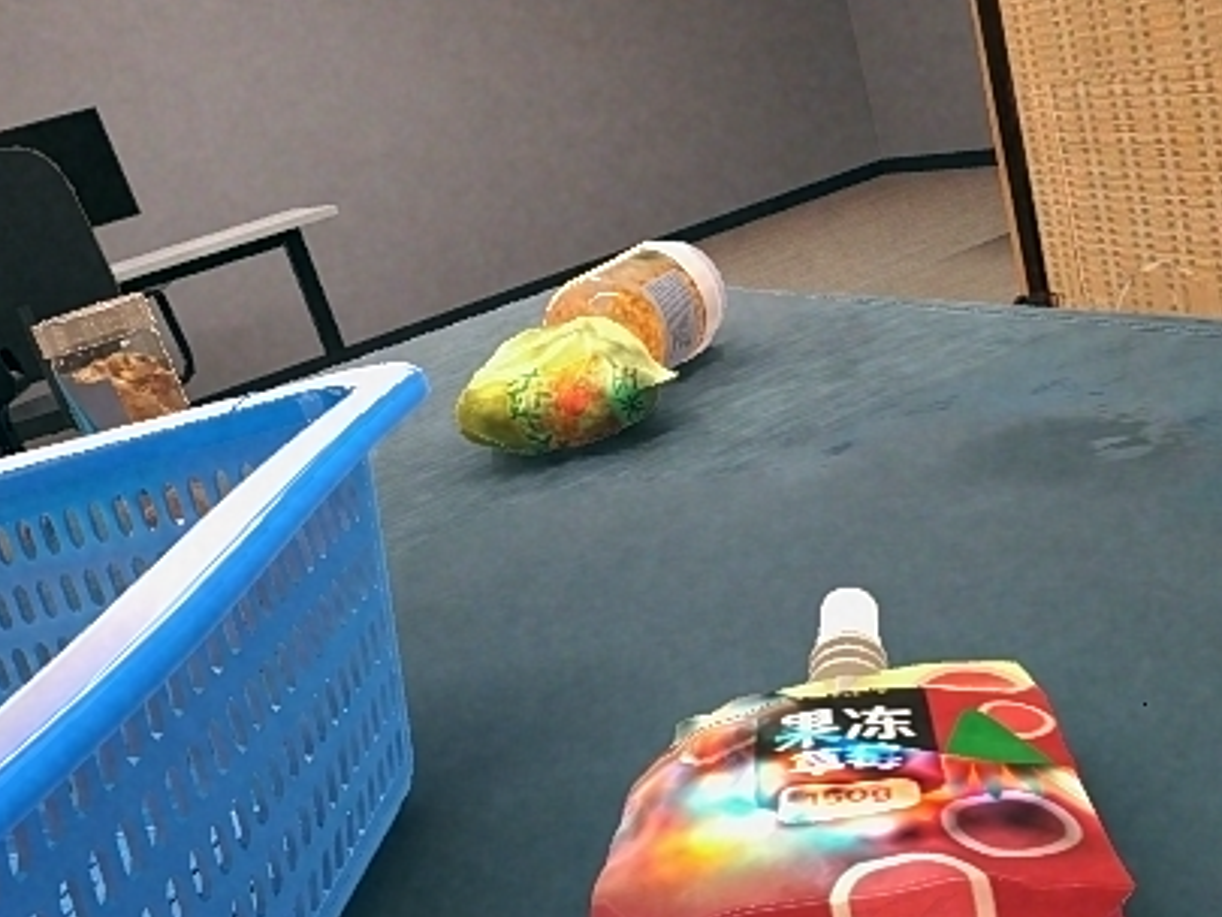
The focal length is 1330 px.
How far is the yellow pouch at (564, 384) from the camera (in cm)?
62.3
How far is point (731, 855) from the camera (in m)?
0.223
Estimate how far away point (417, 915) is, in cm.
30.0
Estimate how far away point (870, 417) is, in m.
0.556
